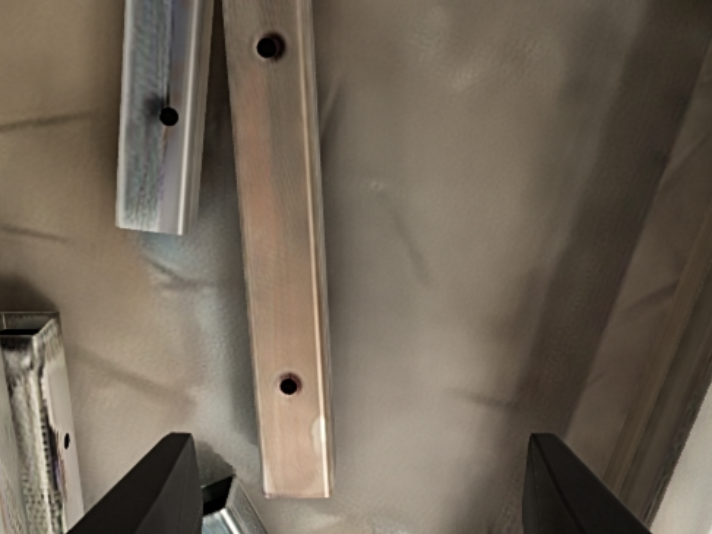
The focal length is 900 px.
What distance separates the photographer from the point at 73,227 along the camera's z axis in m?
0.199

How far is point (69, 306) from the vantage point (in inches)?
8.08

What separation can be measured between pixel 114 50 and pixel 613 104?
10.5 cm

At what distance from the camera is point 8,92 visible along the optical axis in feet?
0.623

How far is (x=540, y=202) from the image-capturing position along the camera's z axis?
7.62 inches

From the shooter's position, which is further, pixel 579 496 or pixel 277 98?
pixel 277 98

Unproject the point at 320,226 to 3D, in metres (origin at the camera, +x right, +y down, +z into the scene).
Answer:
(-0.007, -0.009, 0.186)

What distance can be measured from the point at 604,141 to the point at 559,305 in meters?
0.038

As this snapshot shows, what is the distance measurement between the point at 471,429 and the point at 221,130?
0.090m

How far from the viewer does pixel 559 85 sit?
186mm

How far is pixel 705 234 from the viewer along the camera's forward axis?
183 mm

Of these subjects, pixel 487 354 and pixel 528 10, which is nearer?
pixel 528 10

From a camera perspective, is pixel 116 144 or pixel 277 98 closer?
pixel 277 98

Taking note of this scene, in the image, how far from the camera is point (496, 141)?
7.46 inches

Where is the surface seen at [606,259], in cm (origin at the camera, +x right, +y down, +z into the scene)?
(5.5, -0.2, 19.7)

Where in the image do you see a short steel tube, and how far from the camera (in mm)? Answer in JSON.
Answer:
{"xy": [290, 288], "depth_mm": 185}

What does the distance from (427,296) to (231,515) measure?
0.067 metres

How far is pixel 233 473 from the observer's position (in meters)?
0.218
